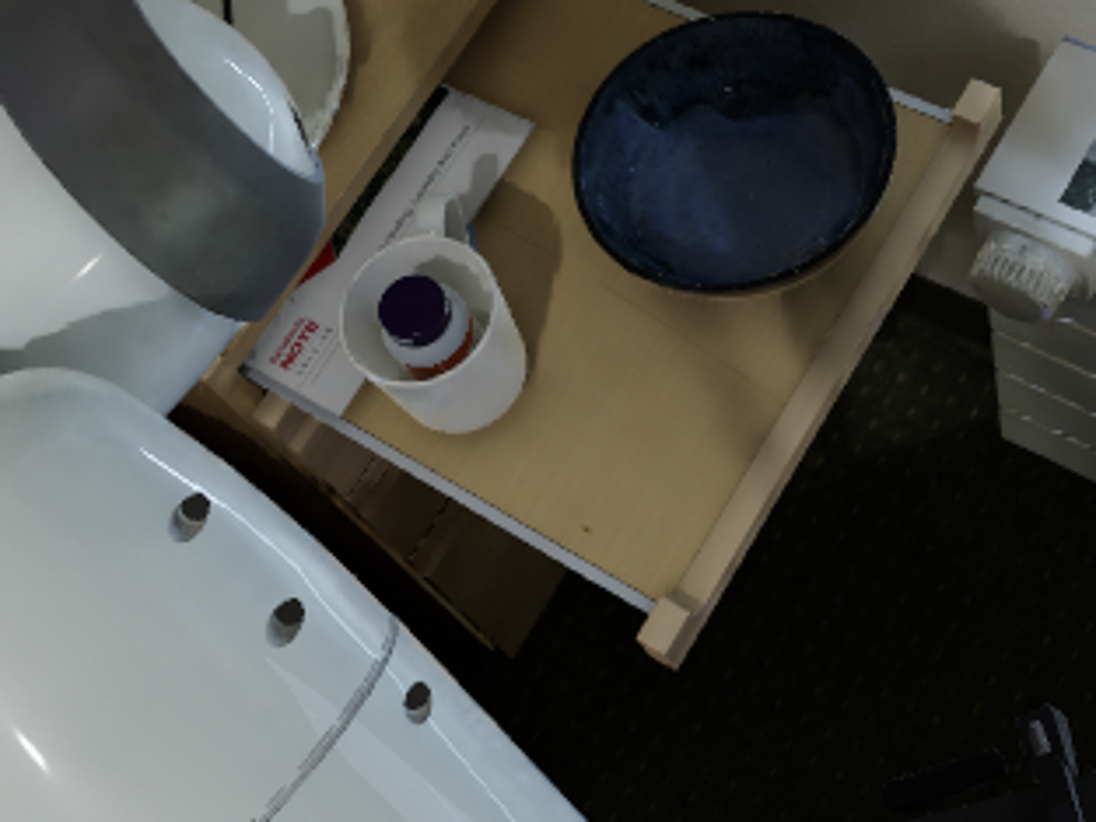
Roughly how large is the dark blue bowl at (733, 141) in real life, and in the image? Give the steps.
Physical size ≈ 18.6 cm
Edge pixels: (571, 155), (895, 155)
Size in the image = 895 - 571 = 324 px
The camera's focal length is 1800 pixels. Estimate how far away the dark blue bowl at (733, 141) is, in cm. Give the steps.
Depth = focal length * physical size / size in the image = 1800 * 18.6 / 324 = 103.3 cm
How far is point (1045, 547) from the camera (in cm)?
161.7
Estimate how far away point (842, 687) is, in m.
1.610
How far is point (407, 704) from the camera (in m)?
0.396
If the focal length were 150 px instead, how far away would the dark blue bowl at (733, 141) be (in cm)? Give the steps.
Depth = focal length * physical size / size in the image = 150 * 18.6 / 324 = 8.6 cm
